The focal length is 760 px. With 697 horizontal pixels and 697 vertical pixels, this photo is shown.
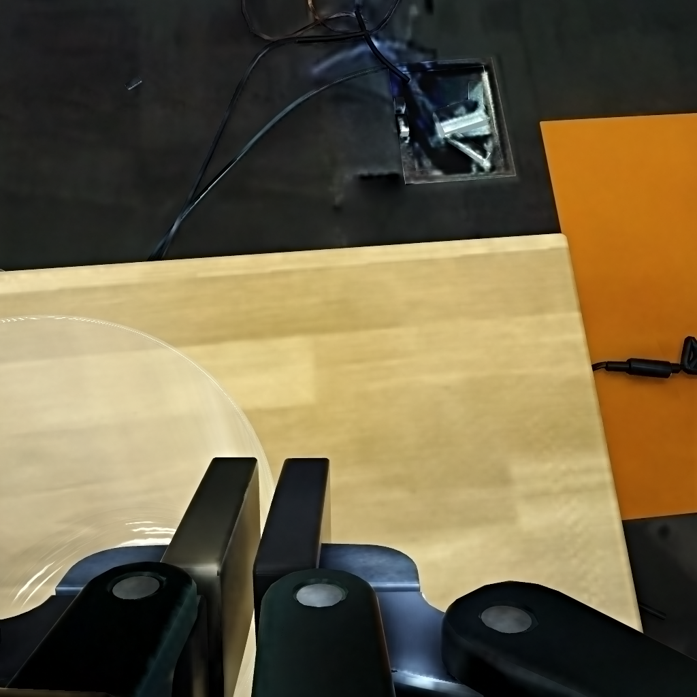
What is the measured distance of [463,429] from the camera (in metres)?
0.280

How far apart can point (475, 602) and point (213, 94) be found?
1.191 m

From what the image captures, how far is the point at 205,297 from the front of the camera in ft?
0.951

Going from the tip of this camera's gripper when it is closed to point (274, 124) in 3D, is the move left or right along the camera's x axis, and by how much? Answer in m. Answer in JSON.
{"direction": "left", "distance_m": 0.100}

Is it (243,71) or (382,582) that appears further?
(243,71)

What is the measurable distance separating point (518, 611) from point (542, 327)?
231 millimetres

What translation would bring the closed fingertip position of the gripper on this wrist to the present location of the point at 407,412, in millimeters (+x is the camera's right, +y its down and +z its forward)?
(34, -4, 157)

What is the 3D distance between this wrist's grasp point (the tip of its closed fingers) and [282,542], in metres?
0.033

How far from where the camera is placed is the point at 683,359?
1062mm

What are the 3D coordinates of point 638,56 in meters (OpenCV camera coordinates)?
(0.469, -0.473, 1.226)

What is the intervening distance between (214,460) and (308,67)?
3.826 ft

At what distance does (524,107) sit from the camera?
118.7 centimetres

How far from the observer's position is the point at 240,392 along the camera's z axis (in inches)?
11.02

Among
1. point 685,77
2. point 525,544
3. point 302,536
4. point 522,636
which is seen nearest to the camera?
point 522,636

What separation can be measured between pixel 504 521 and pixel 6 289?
0.669ft

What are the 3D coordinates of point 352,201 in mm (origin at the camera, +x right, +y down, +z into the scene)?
(6, -218, 1126)

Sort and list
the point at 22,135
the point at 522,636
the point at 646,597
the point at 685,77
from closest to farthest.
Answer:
the point at 522,636 < the point at 646,597 < the point at 22,135 < the point at 685,77

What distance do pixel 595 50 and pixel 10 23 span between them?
93.0cm

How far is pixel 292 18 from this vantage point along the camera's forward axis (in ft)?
3.986

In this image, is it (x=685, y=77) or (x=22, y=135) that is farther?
(x=685, y=77)

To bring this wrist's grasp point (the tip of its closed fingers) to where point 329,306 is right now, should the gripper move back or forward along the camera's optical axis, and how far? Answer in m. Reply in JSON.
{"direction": "forward", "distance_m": 0.168}

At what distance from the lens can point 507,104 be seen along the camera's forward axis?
1.188 metres

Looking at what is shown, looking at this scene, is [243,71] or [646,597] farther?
[243,71]

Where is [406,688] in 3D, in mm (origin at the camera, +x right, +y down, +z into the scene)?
(5, 32, 71)

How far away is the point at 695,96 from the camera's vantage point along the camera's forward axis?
1209mm

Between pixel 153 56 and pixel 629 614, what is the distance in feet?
3.746

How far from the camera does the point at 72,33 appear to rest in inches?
46.74
